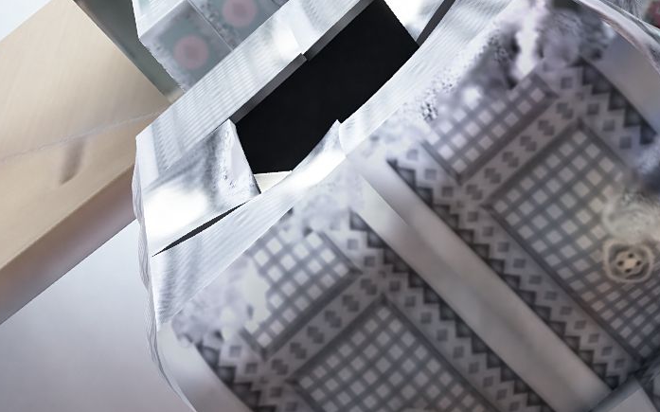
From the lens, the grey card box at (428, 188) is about 624 mm away.
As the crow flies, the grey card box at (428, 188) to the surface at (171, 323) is 66 mm.
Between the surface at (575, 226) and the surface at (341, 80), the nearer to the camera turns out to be the surface at (575, 226).
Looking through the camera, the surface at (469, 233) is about 631 mm away.
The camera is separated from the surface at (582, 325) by 640 mm.
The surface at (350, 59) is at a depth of 806 mm.
